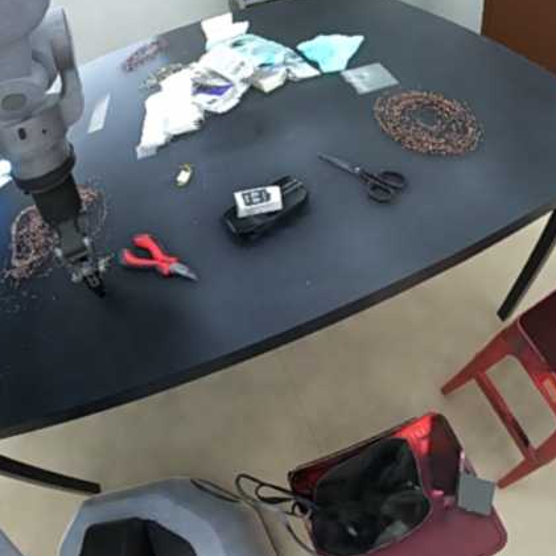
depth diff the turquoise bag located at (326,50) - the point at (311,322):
14 in
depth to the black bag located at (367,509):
19 in
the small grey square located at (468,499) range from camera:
18 in
